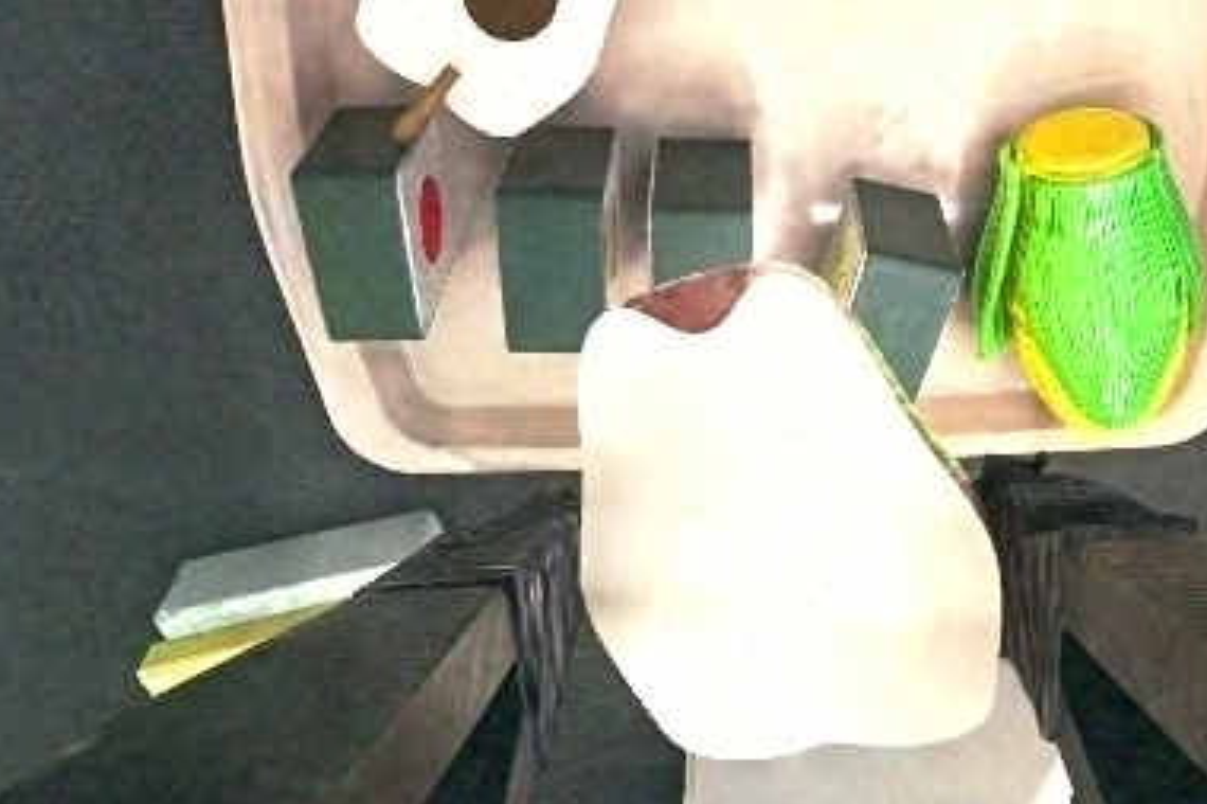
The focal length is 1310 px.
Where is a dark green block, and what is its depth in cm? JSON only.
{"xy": [357, 230], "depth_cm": 25.4}
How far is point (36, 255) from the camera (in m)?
0.299
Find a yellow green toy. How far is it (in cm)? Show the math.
Position in the image: (1100, 316)
Opposite edges: (1022, 309), (1187, 286)
Apparent size = sqrt((1187 - 1022)^2 + (309 - 286)^2) = 167 px
Actual size ≈ 3.3 cm
Depth = focal length * actual size / apparent size = 1310 * 3.3 / 167 = 25.9 cm
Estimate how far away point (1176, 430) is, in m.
0.319
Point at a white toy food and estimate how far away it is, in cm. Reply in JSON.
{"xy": [503, 11], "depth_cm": 24.8}
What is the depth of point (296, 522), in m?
0.341
